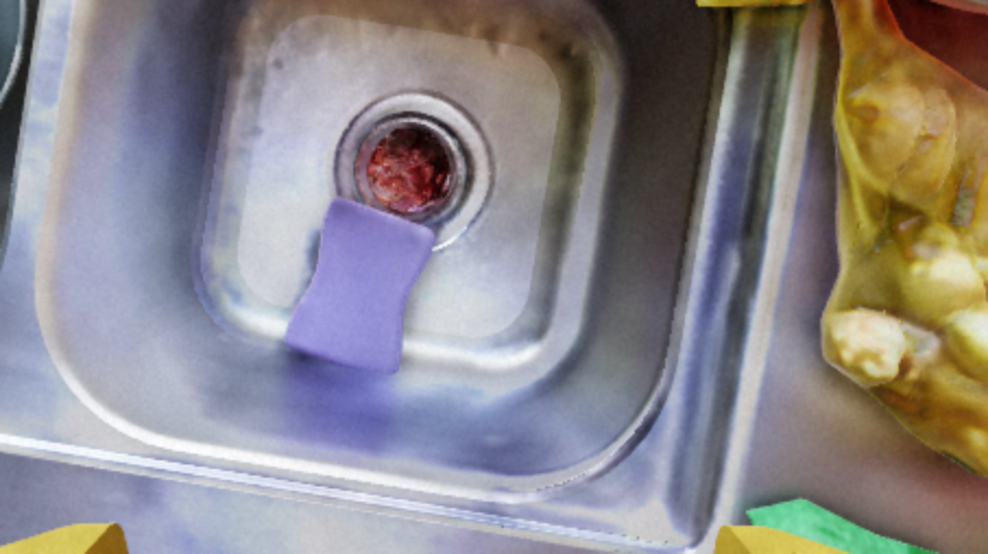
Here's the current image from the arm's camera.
The lateral shift required before the jaws line up with the purple sponge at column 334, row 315 is 6.2 centimetres to the left.
With the gripper as reference, the spot at column 398, row 415 sits to the left.
The gripper's remaining advance to be level with the purple sponge is 38.3 centimetres.
